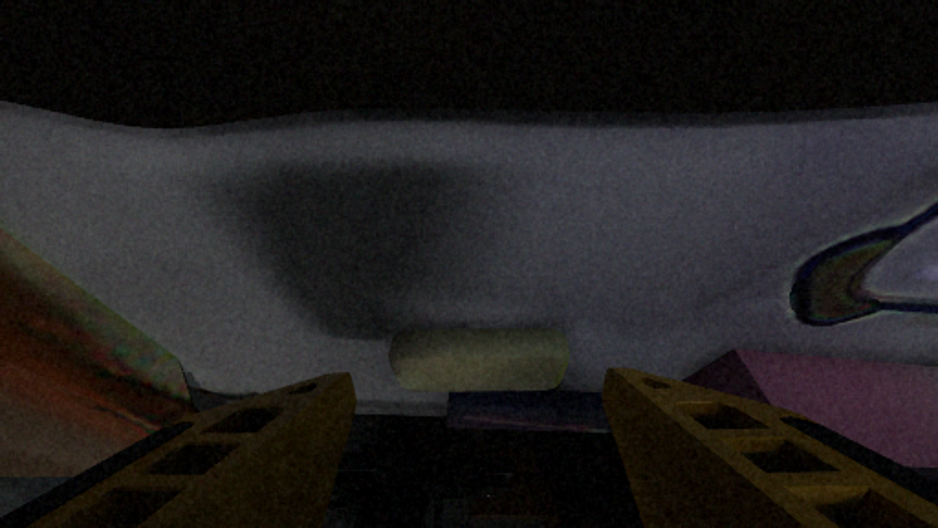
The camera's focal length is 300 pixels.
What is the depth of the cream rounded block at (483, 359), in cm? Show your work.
Actual span: about 5.7 cm
Endpoints: (390, 361), (569, 358)
Apparent span = sqrt((569 - 390)^2 + (361 - 358)^2) = 179 px
Depth = focal length * actual span / apparent span = 300 * 5.7 / 179 = 9.6 cm
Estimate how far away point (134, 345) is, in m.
0.108
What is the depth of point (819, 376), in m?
0.109
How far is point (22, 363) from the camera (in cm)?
8.9
